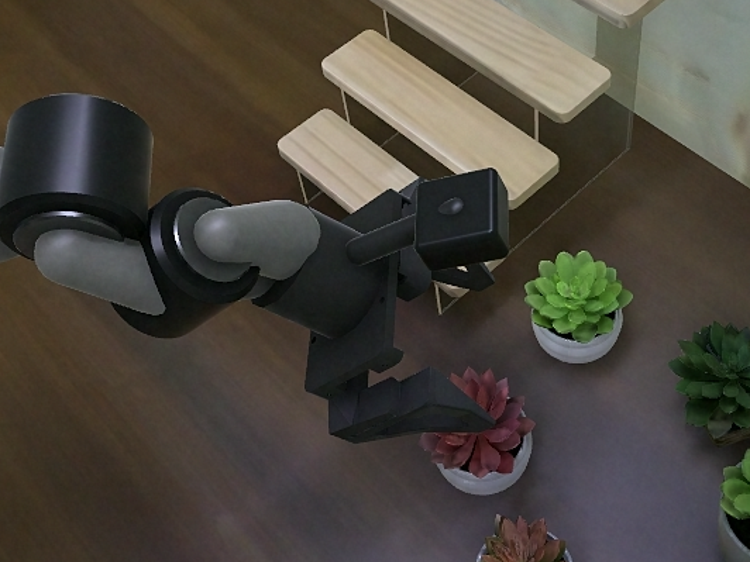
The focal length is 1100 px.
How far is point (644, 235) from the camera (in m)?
0.83
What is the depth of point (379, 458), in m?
0.73
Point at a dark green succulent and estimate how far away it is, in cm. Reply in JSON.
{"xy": [742, 366], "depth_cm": 68.0}
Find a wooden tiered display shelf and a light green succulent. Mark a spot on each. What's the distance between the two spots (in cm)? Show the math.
Wooden tiered display shelf: at (420, 106), depth ≈ 78.8 cm
Light green succulent: at (571, 328), depth ≈ 71.5 cm
Difference in the image plane ≈ 18.1 cm
Depth difference = 78.8 − 71.5 = 7.3 cm
Total distance = √(difference in the image plane² + depth difference²) = √(18.1² + 7.3²) = 19.5 cm
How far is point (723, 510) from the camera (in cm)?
63.7
